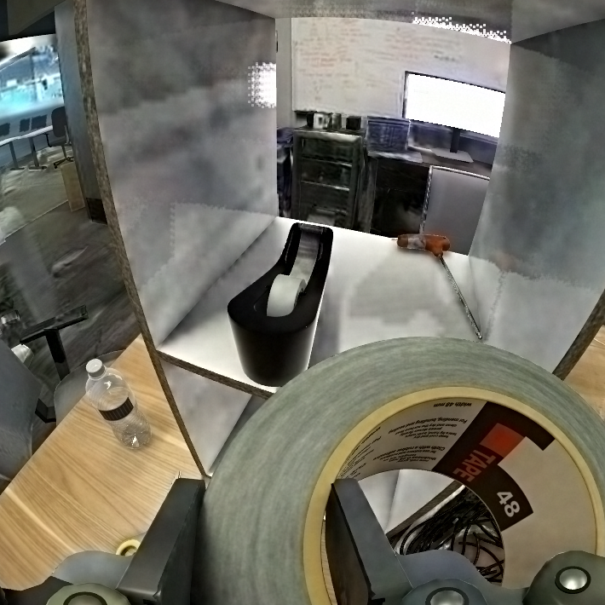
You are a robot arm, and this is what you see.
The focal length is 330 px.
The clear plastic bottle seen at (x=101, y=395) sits 38.8 cm from the camera.
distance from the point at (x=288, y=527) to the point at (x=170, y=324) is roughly 26.0 cm
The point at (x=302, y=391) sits 8.7 cm from the camera.
